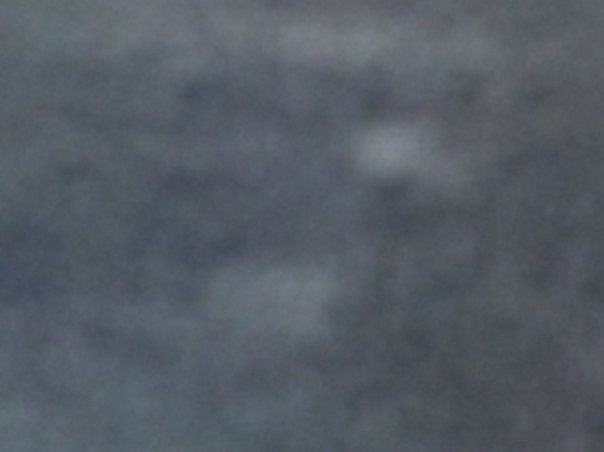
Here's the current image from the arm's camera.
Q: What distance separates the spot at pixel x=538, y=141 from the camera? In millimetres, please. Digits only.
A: 261
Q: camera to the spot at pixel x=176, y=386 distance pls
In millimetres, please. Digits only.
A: 255
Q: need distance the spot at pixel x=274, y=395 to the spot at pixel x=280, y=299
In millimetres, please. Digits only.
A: 13
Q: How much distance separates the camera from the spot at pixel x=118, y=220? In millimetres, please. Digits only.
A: 254
